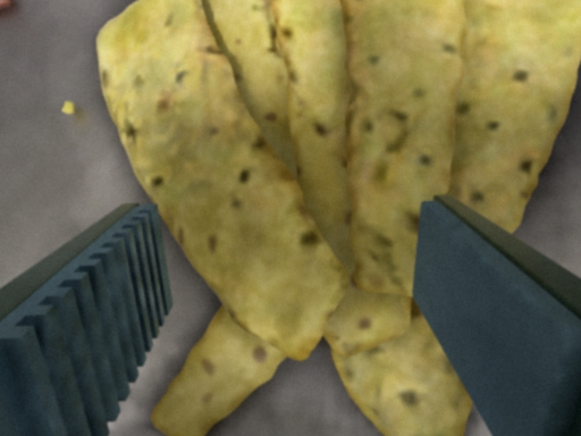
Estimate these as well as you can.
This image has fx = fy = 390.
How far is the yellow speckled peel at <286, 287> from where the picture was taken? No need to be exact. 13 cm
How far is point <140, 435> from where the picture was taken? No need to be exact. 15 cm
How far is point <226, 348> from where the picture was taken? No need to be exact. 15 cm
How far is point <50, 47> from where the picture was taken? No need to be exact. 18 cm
